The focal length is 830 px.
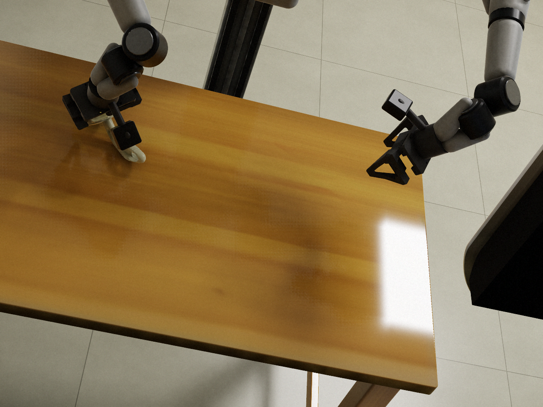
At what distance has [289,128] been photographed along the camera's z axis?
1.752m

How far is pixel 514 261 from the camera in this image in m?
1.155

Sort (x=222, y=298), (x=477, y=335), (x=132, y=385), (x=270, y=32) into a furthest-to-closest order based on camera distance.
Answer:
(x=270, y=32)
(x=477, y=335)
(x=132, y=385)
(x=222, y=298)

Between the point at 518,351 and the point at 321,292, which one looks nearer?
the point at 321,292

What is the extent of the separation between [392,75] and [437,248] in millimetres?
815

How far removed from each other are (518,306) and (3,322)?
138.8 centimetres

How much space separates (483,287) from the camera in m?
1.217

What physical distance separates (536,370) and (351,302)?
1204mm

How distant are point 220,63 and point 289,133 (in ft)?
1.205

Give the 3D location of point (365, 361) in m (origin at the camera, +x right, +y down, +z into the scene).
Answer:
(0.164, 0.275, 1.438)

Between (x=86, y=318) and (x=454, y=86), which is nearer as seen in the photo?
(x=86, y=318)

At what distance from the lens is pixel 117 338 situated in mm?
2180

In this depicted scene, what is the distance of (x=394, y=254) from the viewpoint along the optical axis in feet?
5.280

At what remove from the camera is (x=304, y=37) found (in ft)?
10.452

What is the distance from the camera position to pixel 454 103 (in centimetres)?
317.0

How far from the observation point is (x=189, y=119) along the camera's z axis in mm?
1691

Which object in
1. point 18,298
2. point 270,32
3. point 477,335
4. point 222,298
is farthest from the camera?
point 270,32

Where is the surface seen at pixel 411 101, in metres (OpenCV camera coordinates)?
(0.243, -0.177, 1.440)

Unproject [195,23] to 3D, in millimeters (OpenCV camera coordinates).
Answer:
(-281, -669, 3068)

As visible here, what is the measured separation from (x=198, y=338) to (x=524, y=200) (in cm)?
57.4

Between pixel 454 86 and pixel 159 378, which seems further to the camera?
pixel 454 86

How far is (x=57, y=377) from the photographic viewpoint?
2.071 meters

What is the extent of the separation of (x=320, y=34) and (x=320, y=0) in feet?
0.714
